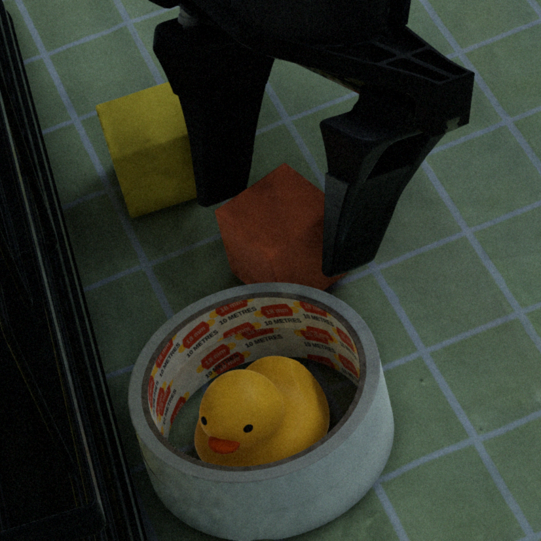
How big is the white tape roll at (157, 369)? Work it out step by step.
True span ≈ 8.9 cm
Edge pixels: (134, 428), (381, 366)
Span in the image = √((381 - 134)² + (428 - 366)²) = 255 px
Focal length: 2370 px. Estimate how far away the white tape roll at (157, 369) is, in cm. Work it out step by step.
Depth = focal length · true span / span in the image = 2370 · 8.9 / 255 = 82.7 cm
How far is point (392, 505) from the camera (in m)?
0.825
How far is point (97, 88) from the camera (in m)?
1.017
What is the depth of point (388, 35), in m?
0.858
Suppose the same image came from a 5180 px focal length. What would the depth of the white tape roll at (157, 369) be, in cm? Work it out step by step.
Depth = focal length · true span / span in the image = 5180 · 8.9 / 255 = 180.8 cm
